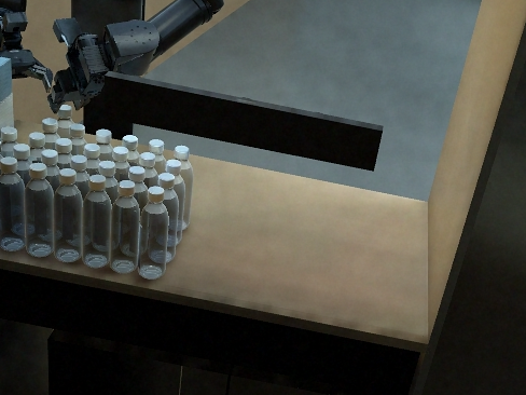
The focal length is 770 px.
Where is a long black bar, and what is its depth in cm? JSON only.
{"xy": [227, 110], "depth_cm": 138.1}
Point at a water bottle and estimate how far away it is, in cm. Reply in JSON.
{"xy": [100, 220], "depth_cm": 154.5}
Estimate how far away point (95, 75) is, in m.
1.560
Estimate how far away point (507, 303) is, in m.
2.227
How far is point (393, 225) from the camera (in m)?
1.960
